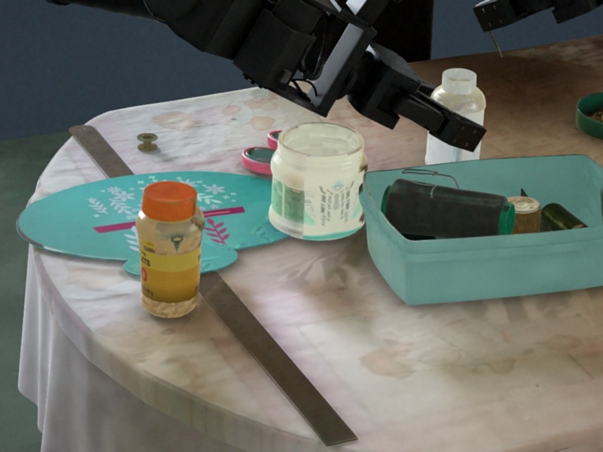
Find the distance between the ruler near (x=267, y=357) and the camera.
[a] 26 ft
[b] 6 ft
[c] 13 ft
b
Could you tell me how far apart the ruler near (x=267, y=357) and the spot at pixel (x=237, y=210) really are?
[a] 1 ft
[b] 2 ft
a
What is the distance between the camera and the white open jar near (x=321, y=209)?
[a] 5 ft
[b] 7 ft
b
From the camera's point of view, is the clear bottle near (x=167, y=247) or the spot at pixel (x=472, y=74) farther away?
[a] the spot at pixel (x=472, y=74)
[b] the clear bottle near (x=167, y=247)
a
what's the real distance the white open jar near (x=321, y=209) to the spot at pixel (x=334, y=23)
Answer in feet. Roughly is fine.
2 ft.
how far apart the spot at pixel (x=471, y=299) and the clear bottle near (x=167, y=247)
Answer in feet. Roughly is fine.
1 ft.
